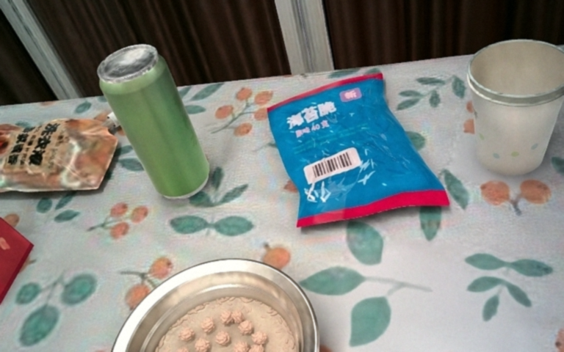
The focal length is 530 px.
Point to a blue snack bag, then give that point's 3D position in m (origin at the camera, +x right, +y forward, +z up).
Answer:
(326, 148), at (0.038, 0.455, 0.024)

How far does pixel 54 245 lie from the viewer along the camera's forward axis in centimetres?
48.0

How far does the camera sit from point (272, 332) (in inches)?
13.95

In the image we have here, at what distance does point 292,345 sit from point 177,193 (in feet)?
0.633

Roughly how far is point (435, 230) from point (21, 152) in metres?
0.407

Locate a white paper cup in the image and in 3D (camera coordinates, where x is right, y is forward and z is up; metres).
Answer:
(508, 149), at (0.174, 0.407, 0.020)

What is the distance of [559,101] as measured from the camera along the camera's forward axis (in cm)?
37.7

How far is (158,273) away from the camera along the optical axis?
17.00 inches

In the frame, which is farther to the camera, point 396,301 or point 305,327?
point 396,301

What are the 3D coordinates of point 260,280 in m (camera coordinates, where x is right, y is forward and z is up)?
(-0.015, 0.364, -0.072)

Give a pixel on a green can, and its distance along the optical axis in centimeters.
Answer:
(138, 68), 40.6 centimeters

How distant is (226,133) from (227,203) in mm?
100

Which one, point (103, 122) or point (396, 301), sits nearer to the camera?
point (396, 301)

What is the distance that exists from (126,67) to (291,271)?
0.663ft

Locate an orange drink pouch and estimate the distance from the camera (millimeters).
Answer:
(61, 150), 532 millimeters

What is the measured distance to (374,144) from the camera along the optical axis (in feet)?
1.466

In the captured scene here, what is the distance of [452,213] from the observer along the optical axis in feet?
1.356

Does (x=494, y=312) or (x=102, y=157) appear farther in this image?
(x=102, y=157)

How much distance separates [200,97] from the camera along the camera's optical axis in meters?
0.600

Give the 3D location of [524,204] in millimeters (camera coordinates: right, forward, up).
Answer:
(185, 405, -22)

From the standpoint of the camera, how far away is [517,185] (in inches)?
16.52
